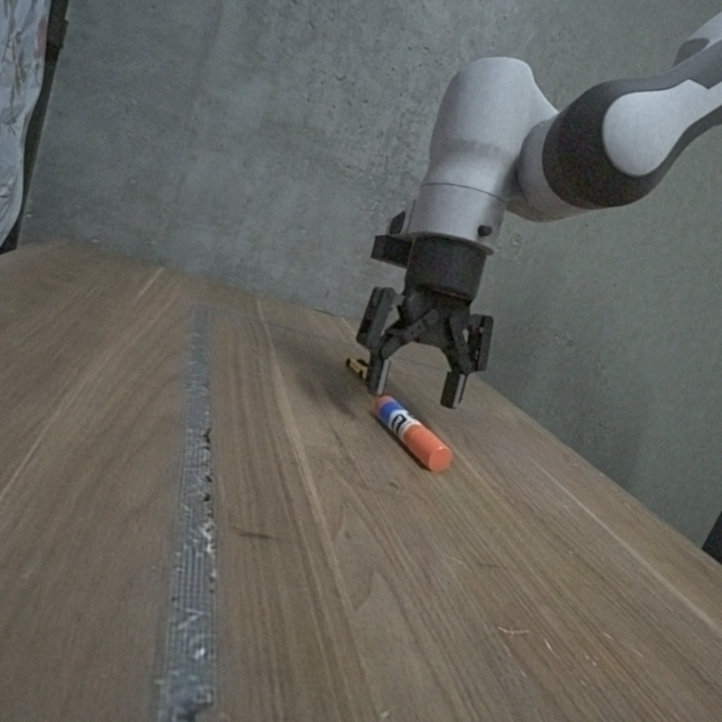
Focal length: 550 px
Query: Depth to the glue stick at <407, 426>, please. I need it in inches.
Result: approx. 20.3in
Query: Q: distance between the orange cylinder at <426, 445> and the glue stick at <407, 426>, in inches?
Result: approx. 1.5in
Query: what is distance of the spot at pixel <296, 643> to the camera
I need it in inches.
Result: approx. 9.5in
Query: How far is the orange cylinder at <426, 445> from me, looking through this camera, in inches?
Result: approx. 19.0in
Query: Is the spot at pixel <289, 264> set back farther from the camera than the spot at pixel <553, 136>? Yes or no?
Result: yes
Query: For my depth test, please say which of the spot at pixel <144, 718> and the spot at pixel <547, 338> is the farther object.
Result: the spot at pixel <547, 338>
